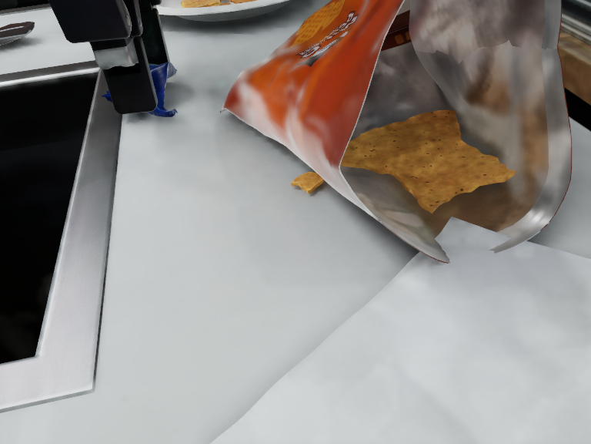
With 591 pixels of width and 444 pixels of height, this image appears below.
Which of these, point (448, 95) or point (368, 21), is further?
point (448, 95)

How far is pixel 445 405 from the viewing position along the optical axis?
13.6 cm

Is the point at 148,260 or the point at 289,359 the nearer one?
the point at 289,359

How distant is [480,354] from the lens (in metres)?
0.146

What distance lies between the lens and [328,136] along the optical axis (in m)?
0.163

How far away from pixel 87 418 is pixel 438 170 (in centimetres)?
14.1

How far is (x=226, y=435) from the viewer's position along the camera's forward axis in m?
0.134

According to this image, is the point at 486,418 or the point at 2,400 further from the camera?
the point at 2,400

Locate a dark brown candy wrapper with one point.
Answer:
(11, 30)

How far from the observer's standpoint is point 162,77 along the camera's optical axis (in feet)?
1.016

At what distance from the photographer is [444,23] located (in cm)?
21.7

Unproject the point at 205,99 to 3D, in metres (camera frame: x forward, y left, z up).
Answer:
(0.316, 0.049, 0.067)

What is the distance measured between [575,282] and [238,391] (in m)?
0.099

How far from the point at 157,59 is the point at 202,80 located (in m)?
0.028

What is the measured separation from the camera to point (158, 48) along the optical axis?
32.7cm

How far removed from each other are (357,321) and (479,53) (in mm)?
114

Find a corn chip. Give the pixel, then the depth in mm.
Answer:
(435, 153), 218 mm

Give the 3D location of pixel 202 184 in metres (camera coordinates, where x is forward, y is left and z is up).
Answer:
(0.240, 0.039, 0.016)

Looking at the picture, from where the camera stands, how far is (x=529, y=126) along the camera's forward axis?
191 millimetres
